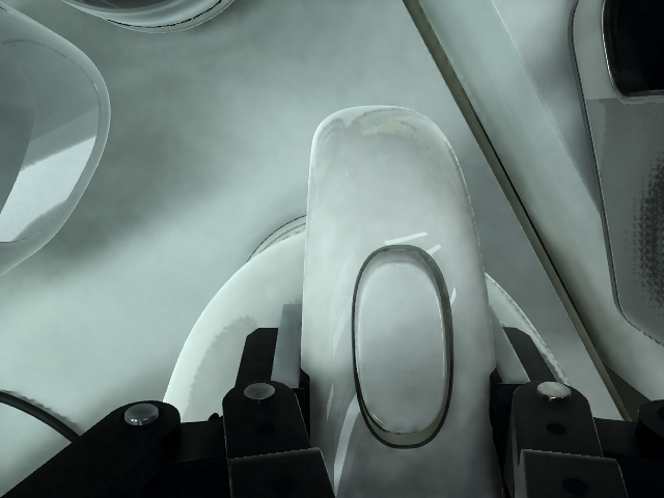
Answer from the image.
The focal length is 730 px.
[INFO] closest between the surface at (653, 33) and the surface at (558, 430): surface at (558, 430)
[INFO] farther from viewpoint the surface at (449, 427) vs the surface at (218, 191): surface at (218, 191)
[INFO] the surface at (19, 487)/the surface at (440, 419) closer to camera: surface at (19, 487)
[INFO] distance camera to the surface at (332, 183) (mm): 139
